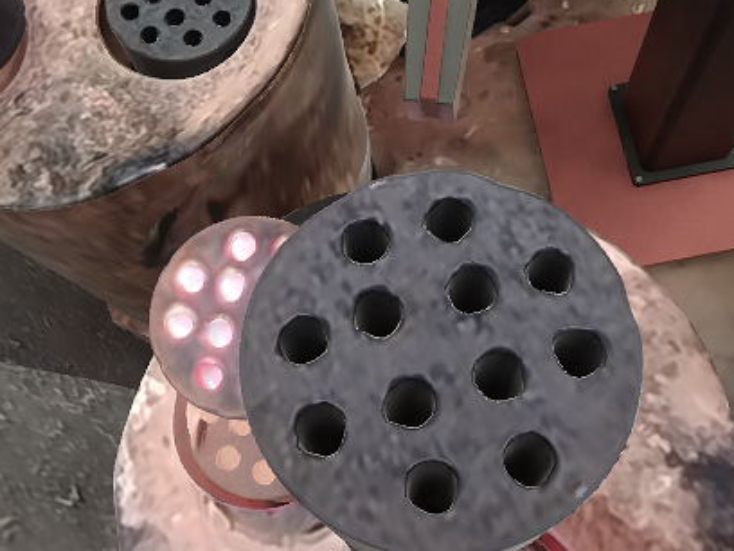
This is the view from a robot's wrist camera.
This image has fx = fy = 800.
[request] Which one is less deep in the scene, the spot at (276, 74) or the spot at (547, 107)?
1: the spot at (276, 74)
2: the spot at (547, 107)
[reply] 1
[request] Next, the distance between the spot at (276, 74) and the spot at (9, 512).
1: 71.3 centimeters
2: 37.6 centimeters
[reply] 2
[request] Quick one: depth of the spot at (576, 204)?
1: 46.7 centimeters
2: 27.5 centimeters
3: 134.5 centimeters
4: 79.2 centimeters
[reply] 3
[request] Which is the more faraway one, the spot at (472, 182) or the spot at (258, 107)?
1: the spot at (258, 107)
2: the spot at (472, 182)
[reply] 1
[request] Please report the distance between the lens and the spot at (9, 512).
1: 18.2 centimeters
2: 40.6 centimeters
3: 27.2 centimeters
4: 60.6 centimeters
[reply] 4
